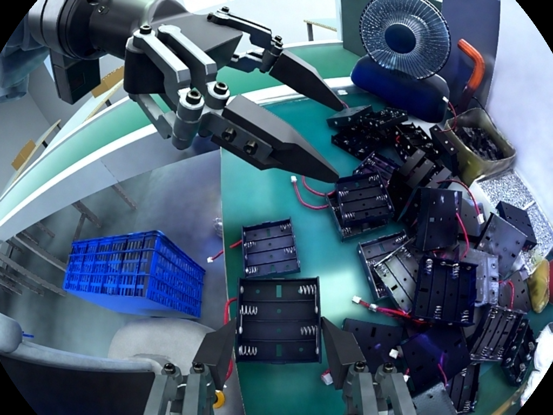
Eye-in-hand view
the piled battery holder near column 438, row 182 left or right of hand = Right.
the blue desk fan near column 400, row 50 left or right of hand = Right.
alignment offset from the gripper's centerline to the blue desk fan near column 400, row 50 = Right: 0.217 metres, up: 0.347 metres.
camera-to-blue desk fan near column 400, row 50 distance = 0.268 metres.
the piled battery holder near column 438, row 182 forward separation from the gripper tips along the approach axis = 0.047 metres.
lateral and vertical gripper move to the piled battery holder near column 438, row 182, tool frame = Right: 0.167 metres, up: 0.103 metres.
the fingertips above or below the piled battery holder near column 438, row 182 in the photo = Below.
